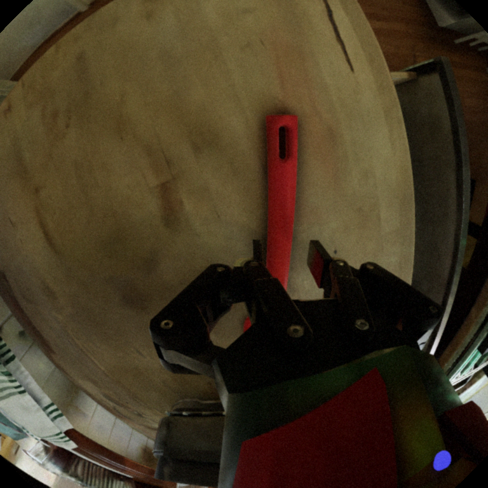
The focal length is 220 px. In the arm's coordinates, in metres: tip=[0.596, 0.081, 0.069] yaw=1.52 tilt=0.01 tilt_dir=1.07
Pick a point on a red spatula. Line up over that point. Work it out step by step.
Red spatula: at (278, 199)
Spot straight below the gripper: (282, 244)
Gap right in the image ≈ -0.006 m
Gap up in the image ≈ 0.037 m
Image right, in the arm's axes = (cos(yaw), sin(yaw)) = (cos(1.52), sin(1.52)) = (0.051, 0.999)
Image up, in the arm's axes = (-sin(yaw), cos(yaw)) = (-0.999, 0.051)
Move = gap right · image right + gap up · image up = -0.006 · (0.051, 0.999) + 0.037 · (-0.999, 0.051) = (-0.037, -0.004) m
New position = tip + move = (0.596, 0.081) + (-0.037, -0.004) = (0.559, 0.077) m
Distance to move = √((-0.037)² + (-0.004)²) = 0.037 m
Lined up already (within 0.02 m)? 0.037 ≥ 0.02, so no
